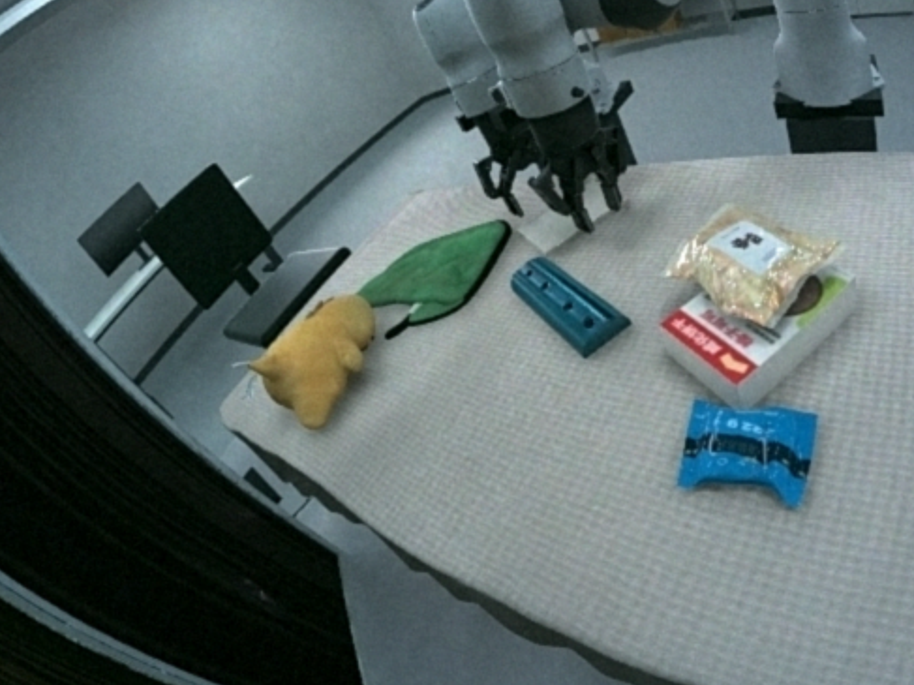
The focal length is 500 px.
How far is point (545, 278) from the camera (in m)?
0.56
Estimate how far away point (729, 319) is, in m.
0.38
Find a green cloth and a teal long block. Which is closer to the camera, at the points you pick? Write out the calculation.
Green cloth: pixel (440, 278), depth: about 69.7 cm
Teal long block: pixel (548, 280), depth: about 55.9 cm
Depths: 55.9 < 69.7
Answer: teal long block
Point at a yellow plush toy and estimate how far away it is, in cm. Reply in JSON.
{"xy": [291, 372], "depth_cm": 57.1}
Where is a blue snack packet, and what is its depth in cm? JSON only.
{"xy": [746, 445], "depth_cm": 32.1}
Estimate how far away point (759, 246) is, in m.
0.36
